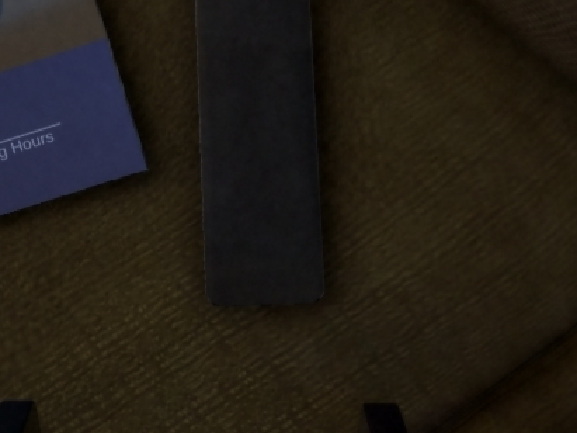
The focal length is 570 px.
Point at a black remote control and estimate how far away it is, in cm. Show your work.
Pixel: (239, 184)
Edge pixels: (198, 68), (312, 64)
Span in the image = sqrt((312 - 198)^2 + (68 - 64)^2) = 114 px
Real span ≈ 4.3 cm
Distance = focal length * real span / span in the image = 570 * 4.3 / 114 = 21.5 cm
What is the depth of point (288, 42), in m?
0.214
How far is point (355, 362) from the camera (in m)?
0.228
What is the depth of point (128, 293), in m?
0.226
